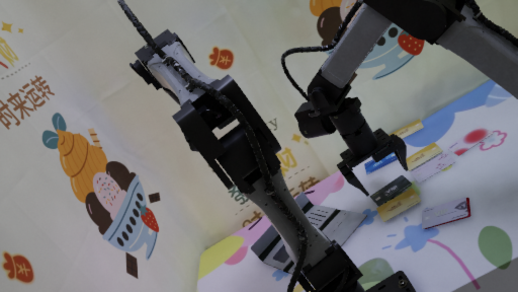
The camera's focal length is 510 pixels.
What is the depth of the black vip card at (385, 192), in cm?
109.7
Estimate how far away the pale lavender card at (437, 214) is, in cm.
90.3
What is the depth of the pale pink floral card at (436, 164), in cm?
102.0
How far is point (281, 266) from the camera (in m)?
1.105
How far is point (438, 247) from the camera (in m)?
0.883
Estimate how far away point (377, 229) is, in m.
1.022
